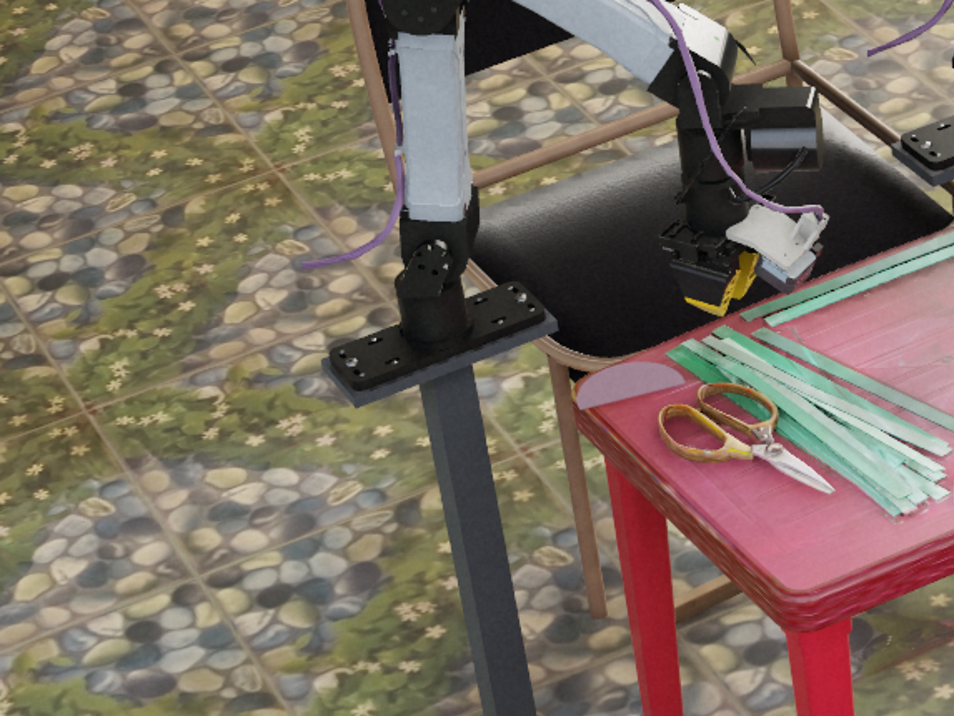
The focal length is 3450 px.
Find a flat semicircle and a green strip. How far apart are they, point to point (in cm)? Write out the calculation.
Flat semicircle: pixel (610, 380), depth ≈ 316.2 cm
Green strip: pixel (798, 385), depth ≈ 310.5 cm
Gap across the image ≈ 17.0 cm
Depth gap = 316.2 - 310.5 = 5.7 cm
Straight-line distance = √(gap across the image² + depth gap²) = √(17.0² + 5.7²) = 17.9 cm
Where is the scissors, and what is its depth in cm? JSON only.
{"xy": [771, 450], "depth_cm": 301.6}
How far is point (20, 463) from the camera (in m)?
4.082
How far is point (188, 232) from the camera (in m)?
4.475
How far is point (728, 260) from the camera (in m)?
3.086
